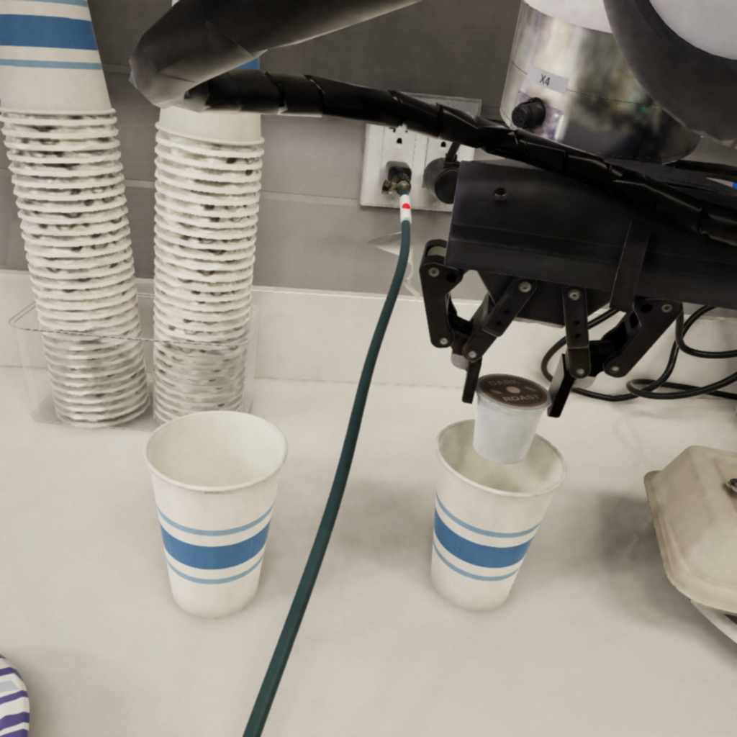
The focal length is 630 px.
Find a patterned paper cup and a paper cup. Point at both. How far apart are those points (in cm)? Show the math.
Patterned paper cup: at (206, 520), depth ~ 36.8 cm
Paper cup: at (481, 515), depth ~ 39.8 cm
Gap across the image ~ 16.7 cm
Depth gap = 39.8 - 36.8 = 3.0 cm
Total distance = sqrt(gap across the image**2 + depth gap**2) = sqrt(16.7**2 + 3.0**2) = 17.0 cm
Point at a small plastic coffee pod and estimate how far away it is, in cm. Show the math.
Position in the image: (511, 399)
Edges: (500, 463), (517, 376)
Size in pixels = sqrt((517 - 500)**2 + (463 - 376)**2) = 89 px
Actual size ~ 6.0 cm
Depth = focal length * actual size / size in pixels = 630 * 6.0 / 89 = 42.5 cm
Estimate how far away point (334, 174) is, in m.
0.656
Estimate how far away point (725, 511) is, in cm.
42.1
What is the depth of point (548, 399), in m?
0.396
